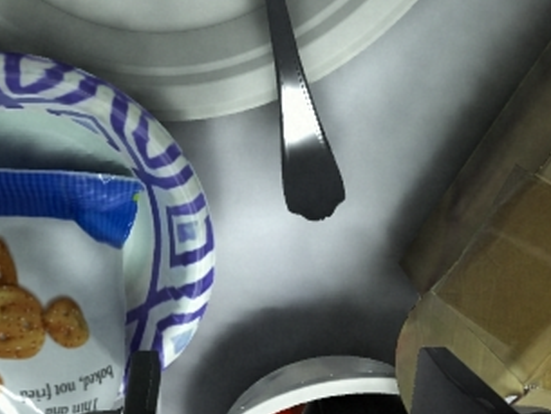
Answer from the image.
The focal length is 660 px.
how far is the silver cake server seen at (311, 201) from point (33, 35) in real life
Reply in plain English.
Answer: Looks like 115 millimeters.
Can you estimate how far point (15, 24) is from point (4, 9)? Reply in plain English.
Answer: approx 6 millimeters
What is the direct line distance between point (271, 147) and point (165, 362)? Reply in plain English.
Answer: About 98 millimeters apart.
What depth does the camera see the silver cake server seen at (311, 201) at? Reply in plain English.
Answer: Depth: 247 millimeters.
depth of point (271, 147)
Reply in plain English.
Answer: Roughly 274 millimeters.
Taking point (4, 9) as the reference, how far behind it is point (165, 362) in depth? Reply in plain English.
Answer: Point (165, 362) is farther by 35 millimeters.
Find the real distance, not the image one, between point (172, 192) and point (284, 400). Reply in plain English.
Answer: Estimated: 90 millimeters.
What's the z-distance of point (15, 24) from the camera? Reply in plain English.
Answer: 228 millimeters or so.
